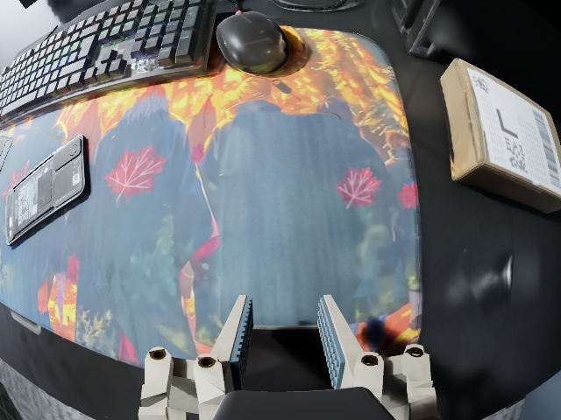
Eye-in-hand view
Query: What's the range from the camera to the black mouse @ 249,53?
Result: approx. 19.2 cm
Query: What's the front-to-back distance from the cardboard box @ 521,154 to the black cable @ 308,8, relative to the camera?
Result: approx. 9.0 cm
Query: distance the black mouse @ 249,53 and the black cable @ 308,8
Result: approx. 13.7 cm
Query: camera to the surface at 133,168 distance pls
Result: approx. 18.9 cm
